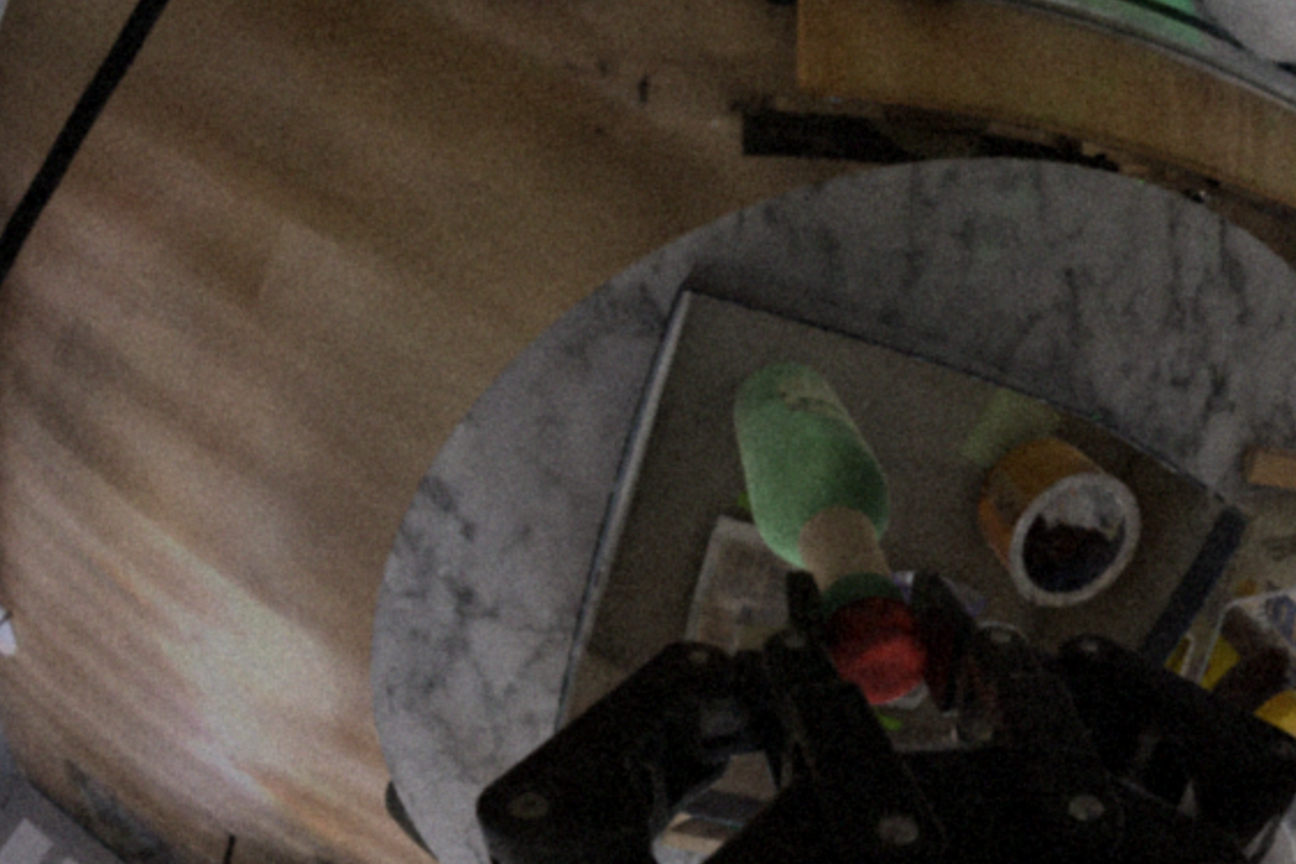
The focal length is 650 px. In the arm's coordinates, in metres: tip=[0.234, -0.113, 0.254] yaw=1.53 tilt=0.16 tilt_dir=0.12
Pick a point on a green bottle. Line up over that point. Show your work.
Green bottle: pixel (786, 460)
Where the gripper would land: (798, 419)
Error right in the picture: about -0.015 m
Error up in the picture: about 0.018 m, after correcting for the viewing angle (in raw pixels, the point is below the landing spot)
Picture right, in the arm's axes = (cos(yaw), sin(yaw)) = (cos(1.53), sin(1.53)) = (0.041, 0.999)
Picture up, in the arm's axes = (-sin(yaw), cos(yaw)) = (-0.999, 0.041)
Move = error right * picture right + error up * picture up = -0.015 * (0.041, 0.999) + 0.018 * (-0.999, 0.041) = (-0.019, -0.014) m
Target = tip + move = (0.234, -0.113) + (-0.019, -0.014) = (0.215, -0.127) m
Length of the move = sqrt((-0.019)^2 + (-0.014)^2) = 0.024 m
Lined up already (within 0.02 m)? 0.024 >= 0.02, so no
